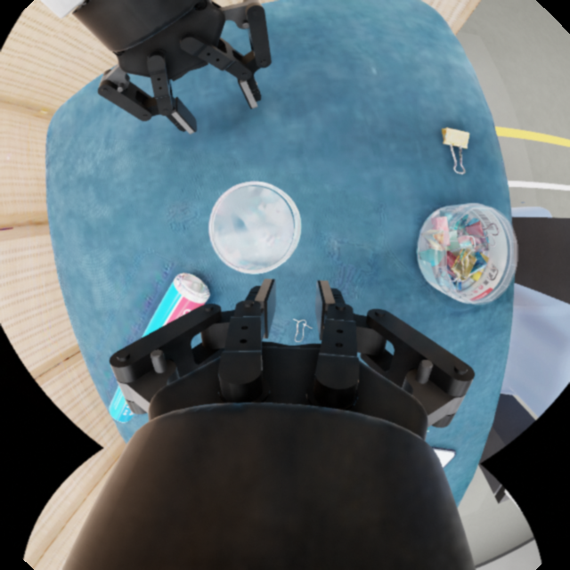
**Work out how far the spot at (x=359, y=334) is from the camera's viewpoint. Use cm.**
Maybe 11.6 cm.

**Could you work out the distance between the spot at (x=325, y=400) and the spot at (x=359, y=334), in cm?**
approx 5.8 cm

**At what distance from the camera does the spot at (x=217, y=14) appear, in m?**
0.100 m or so.

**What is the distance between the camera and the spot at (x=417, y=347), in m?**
The depth is 0.088 m.

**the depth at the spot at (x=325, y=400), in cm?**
About 6.4 cm.

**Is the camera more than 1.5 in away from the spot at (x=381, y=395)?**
Yes.

